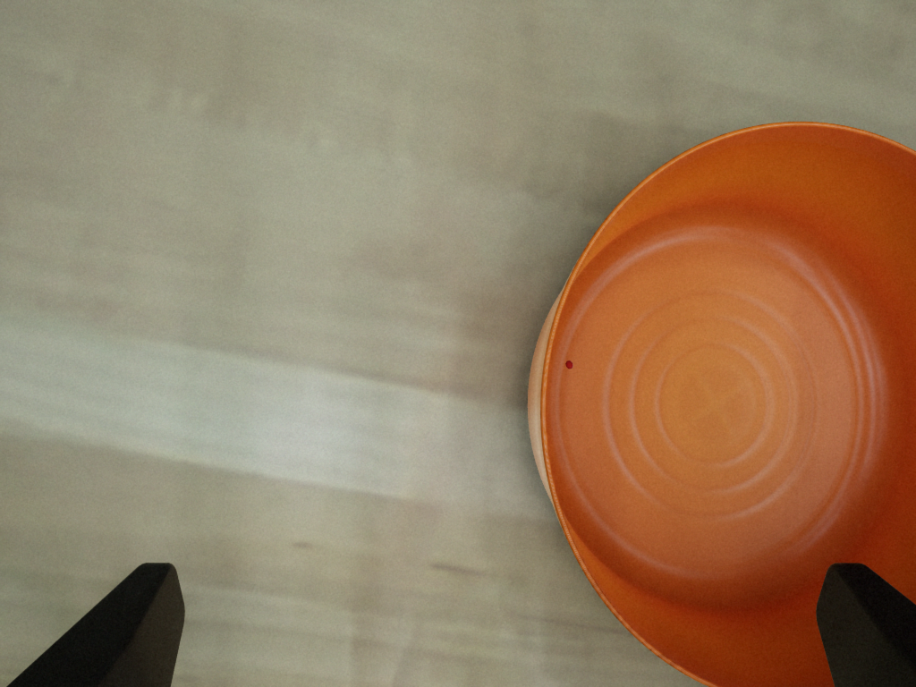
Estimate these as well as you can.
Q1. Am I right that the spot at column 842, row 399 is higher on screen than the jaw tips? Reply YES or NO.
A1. YES

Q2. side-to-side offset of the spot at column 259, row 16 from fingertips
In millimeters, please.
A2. Left 53 mm

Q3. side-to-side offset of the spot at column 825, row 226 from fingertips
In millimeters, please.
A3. Right 85 mm

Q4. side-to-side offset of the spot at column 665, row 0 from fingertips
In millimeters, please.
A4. Right 48 mm

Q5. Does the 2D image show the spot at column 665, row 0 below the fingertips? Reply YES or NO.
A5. NO

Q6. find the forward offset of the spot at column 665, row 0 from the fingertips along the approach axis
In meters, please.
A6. 0.15 m

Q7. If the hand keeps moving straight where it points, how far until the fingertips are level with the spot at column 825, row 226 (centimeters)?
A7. 11 cm

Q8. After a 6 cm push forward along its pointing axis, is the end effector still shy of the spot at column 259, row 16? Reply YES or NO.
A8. YES

